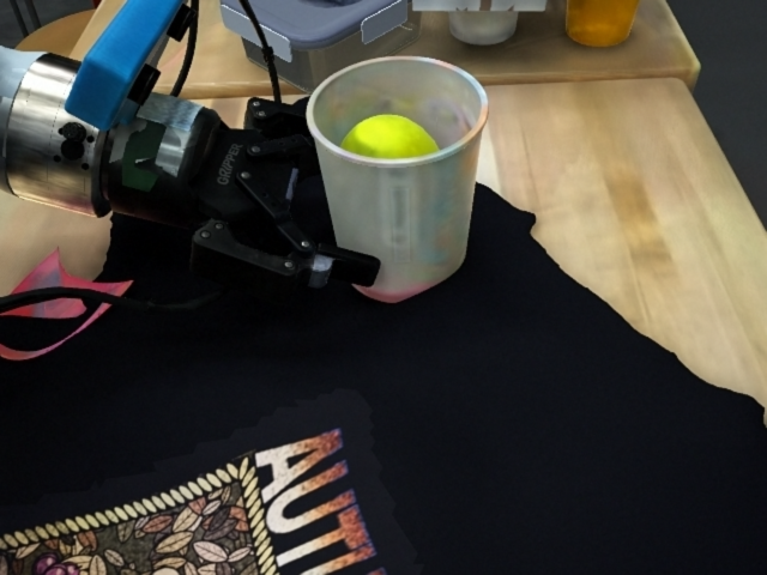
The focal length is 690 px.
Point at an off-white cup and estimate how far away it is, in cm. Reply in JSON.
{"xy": [433, 221], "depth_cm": 38.1}
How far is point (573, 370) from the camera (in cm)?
38.7
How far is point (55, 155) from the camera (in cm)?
37.5
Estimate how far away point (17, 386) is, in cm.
39.7
